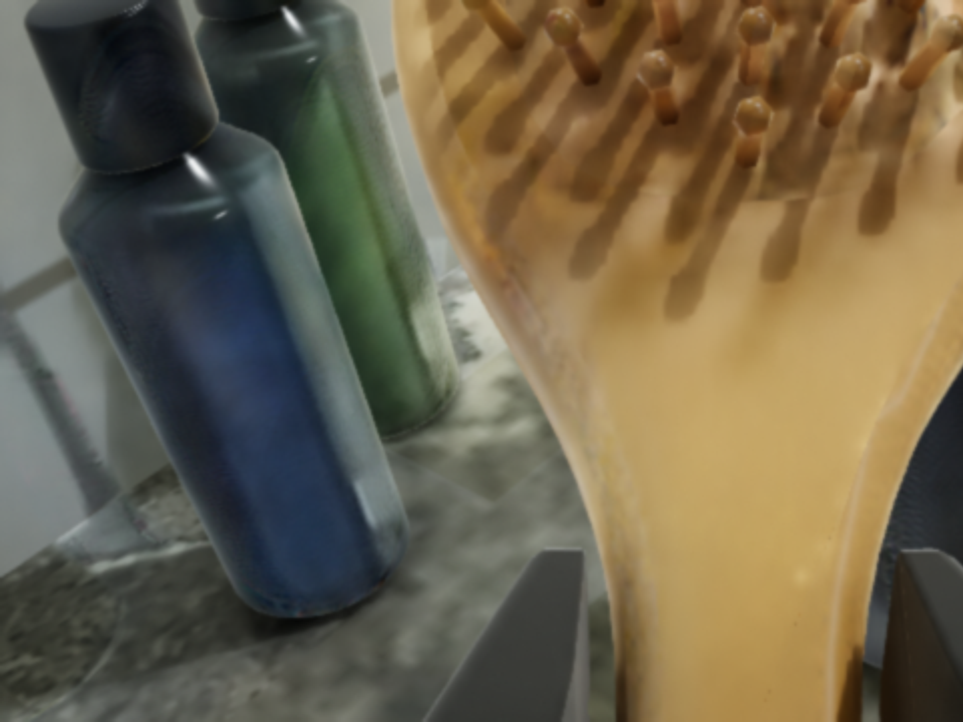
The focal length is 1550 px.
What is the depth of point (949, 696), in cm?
7.9
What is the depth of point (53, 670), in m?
0.381
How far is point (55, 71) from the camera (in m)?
0.303
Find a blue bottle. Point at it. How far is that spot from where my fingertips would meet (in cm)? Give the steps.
Where the fingertips would meet: pixel (737, 622), depth ≈ 9.9 cm
Blue bottle: pixel (267, 432), depth ≈ 34.4 cm
Forward = object depth - fingertip depth = 34.4 - 9.9 = 24.5 cm
Right of the fingertips ≈ -9.0 cm
Down from the fingertips ≈ -0.1 cm
Total distance = sqrt(forward^2 + right^2 + down^2) = sqrt(24.5^2 + (-9.0)^2 + (-0.1)^2) = 26.1 cm
